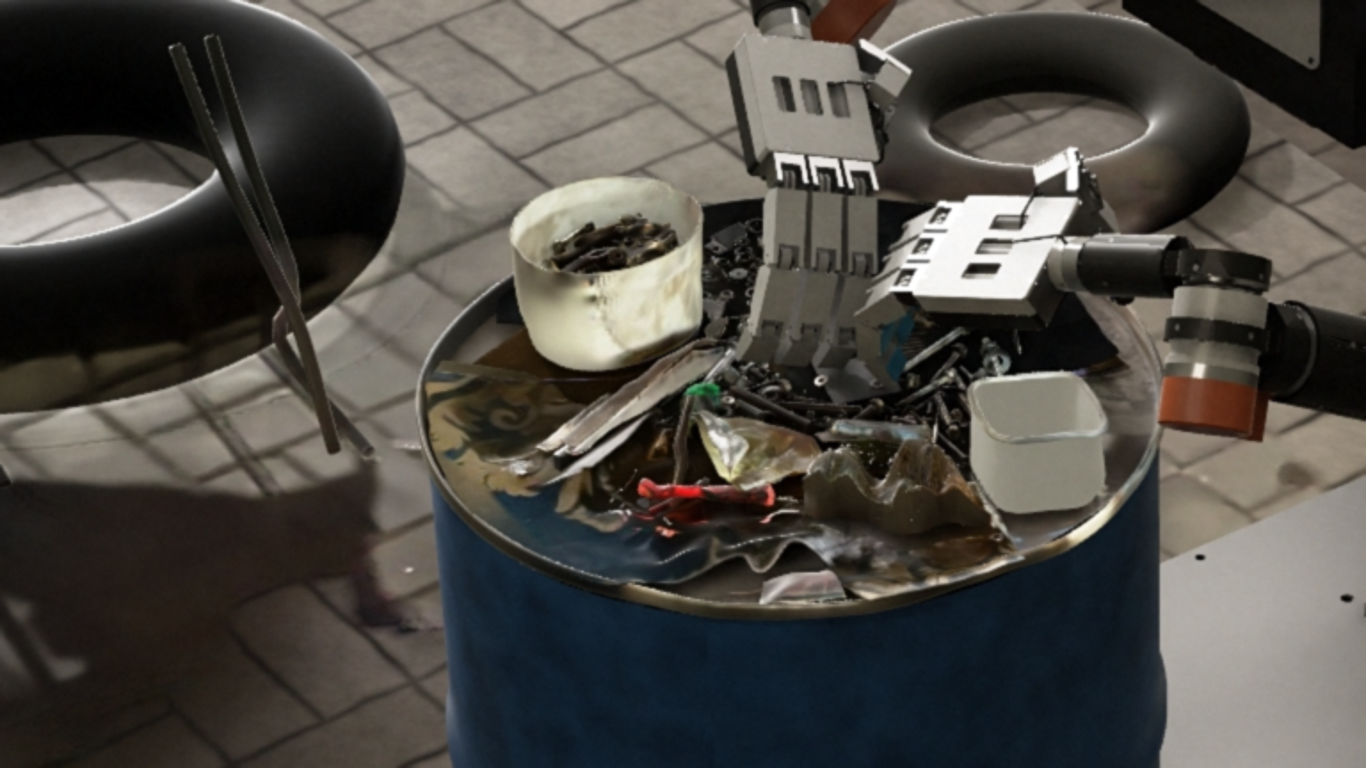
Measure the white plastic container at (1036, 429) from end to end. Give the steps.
Actual size ~ 10.5 cm
Edge pixels: (971, 446), (1102, 438)
Size in the image = sqrt((1102 - 971)**2 + (446 - 438)**2) = 131 px
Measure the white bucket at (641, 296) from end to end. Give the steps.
Actual size ~ 15.0 cm
Edge pixels: (514, 273), (700, 273)
Size in the image = 700 - 514 = 186 px
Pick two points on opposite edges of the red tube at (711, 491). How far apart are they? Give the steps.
Actual size ~ 10.4 cm
Edge pixels: (638, 488), (775, 494)
Size in the image = sqrt((775 - 638)**2 + (494 - 488)**2) = 137 px
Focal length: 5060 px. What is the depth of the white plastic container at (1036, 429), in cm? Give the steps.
Distance = focal length * actual size / size in the image = 5060 * 10.5 / 131 = 405.6 cm
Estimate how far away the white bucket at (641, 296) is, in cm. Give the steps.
Distance = focal length * actual size / size in the image = 5060 * 15.0 / 186 = 408.1 cm
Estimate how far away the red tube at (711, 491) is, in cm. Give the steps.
Distance = focal length * actual size / size in the image = 5060 * 10.4 / 137 = 384.1 cm
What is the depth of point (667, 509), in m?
3.883
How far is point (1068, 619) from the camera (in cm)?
387.1
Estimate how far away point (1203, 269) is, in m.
3.680
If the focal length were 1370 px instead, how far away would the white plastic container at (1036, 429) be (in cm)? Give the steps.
Distance = focal length * actual size / size in the image = 1370 * 10.5 / 131 = 109.8 cm
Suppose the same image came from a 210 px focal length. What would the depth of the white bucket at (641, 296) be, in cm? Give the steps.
Distance = focal length * actual size / size in the image = 210 * 15.0 / 186 = 16.9 cm
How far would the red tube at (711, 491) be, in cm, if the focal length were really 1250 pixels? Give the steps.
Distance = focal length * actual size / size in the image = 1250 * 10.4 / 137 = 94.9 cm
